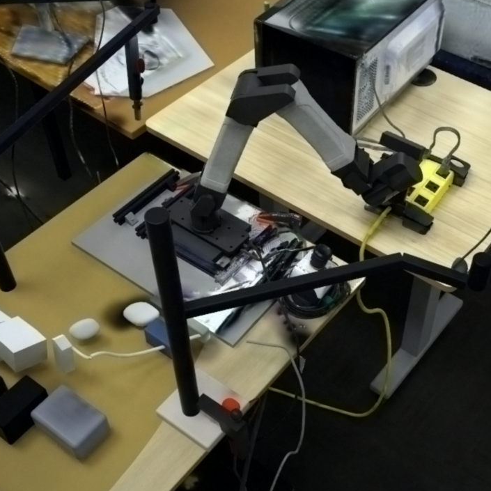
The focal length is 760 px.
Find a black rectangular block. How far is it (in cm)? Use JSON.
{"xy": [3, 415], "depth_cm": 134.5}
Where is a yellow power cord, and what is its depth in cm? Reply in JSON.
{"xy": [388, 367], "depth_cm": 209.5}
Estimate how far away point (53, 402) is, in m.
1.371
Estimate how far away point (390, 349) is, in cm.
204.1
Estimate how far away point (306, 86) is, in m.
1.878
